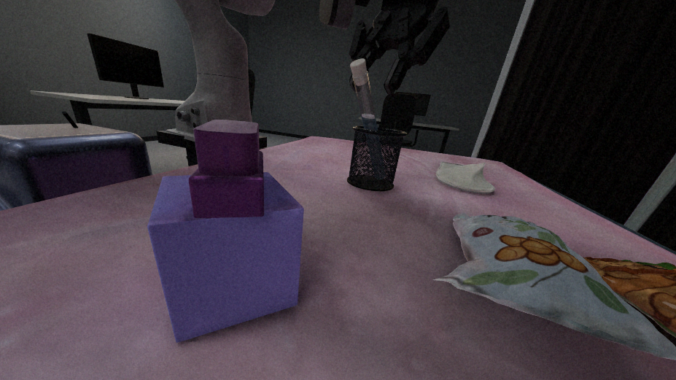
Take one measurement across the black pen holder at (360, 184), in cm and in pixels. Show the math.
Actual span ≈ 7.7 cm
Edge pixels: (351, 156), (398, 161)
Span in pixels = √((398 − 351)² + (161 − 156)²) = 47 px
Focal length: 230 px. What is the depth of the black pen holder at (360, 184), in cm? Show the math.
Depth = focal length × actual span ÷ span in pixels = 230 × 7.7 ÷ 47 = 37.7 cm
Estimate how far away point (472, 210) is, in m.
0.34
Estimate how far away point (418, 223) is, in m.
0.28
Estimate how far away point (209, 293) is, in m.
0.12
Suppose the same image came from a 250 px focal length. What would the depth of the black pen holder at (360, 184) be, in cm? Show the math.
Depth = focal length × actual span ÷ span in pixels = 250 × 7.7 ÷ 47 = 41.0 cm
